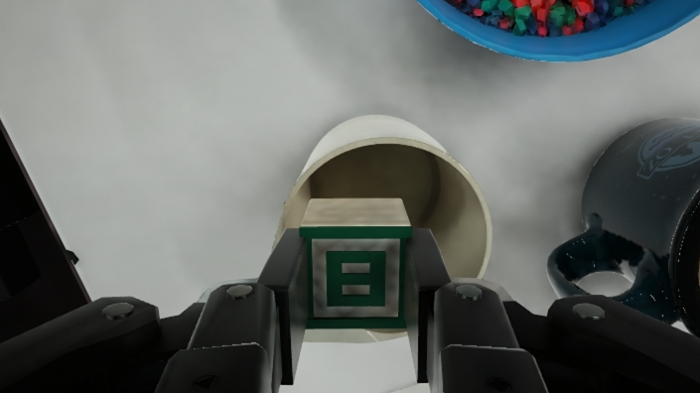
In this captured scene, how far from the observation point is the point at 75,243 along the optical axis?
28.6 centimetres

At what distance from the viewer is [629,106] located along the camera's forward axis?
0.262 meters

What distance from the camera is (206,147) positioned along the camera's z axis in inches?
10.63

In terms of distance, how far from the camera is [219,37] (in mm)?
255

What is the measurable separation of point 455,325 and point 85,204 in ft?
0.883

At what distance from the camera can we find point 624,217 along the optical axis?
0.230m

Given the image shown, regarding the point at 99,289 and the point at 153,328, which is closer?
the point at 153,328

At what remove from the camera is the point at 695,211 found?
182 mm

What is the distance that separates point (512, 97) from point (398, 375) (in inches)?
7.37

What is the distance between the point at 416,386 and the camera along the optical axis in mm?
307

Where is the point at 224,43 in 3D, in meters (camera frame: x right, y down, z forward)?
(-0.067, -0.083, 0.255)

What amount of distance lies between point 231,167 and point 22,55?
0.410 ft

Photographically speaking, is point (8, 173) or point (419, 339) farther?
point (8, 173)

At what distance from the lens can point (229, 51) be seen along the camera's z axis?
0.842 feet

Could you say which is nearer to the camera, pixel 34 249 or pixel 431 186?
pixel 431 186

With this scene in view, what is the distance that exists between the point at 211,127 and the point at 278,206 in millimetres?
58

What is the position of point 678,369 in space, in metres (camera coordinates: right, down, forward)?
(0.043, 0.022, 0.061)
